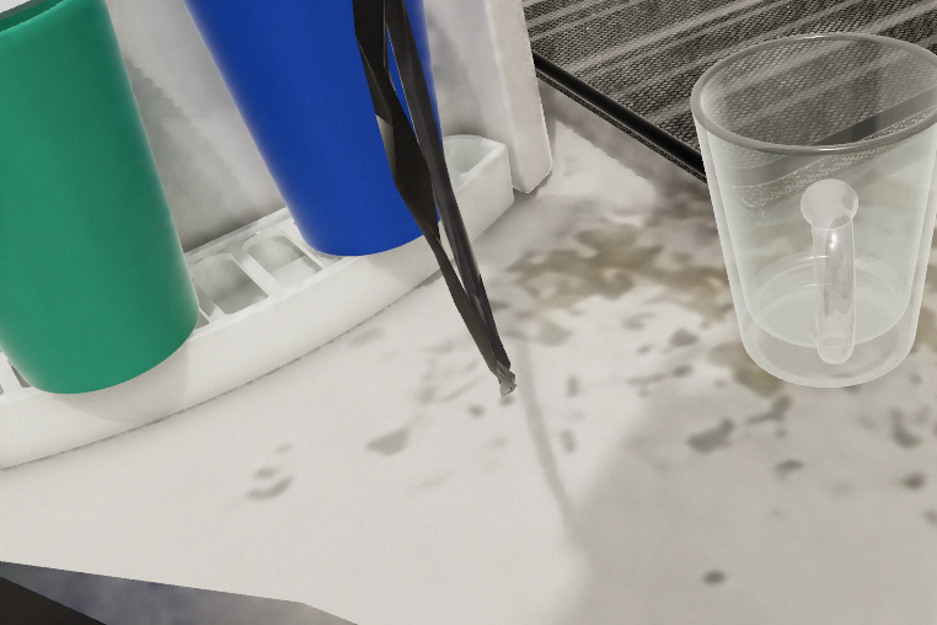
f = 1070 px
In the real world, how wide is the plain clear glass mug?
~6.4 cm.
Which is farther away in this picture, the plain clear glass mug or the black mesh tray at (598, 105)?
The black mesh tray.
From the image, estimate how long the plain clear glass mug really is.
~10.6 cm.
